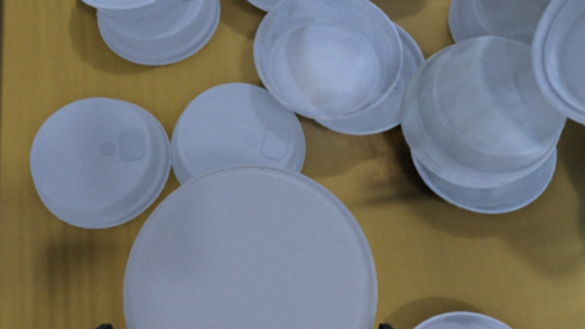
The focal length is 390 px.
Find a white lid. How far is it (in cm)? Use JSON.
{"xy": [115, 153], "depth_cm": 22.3}
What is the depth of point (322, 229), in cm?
11.7
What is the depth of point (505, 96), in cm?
19.8
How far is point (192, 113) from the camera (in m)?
0.229
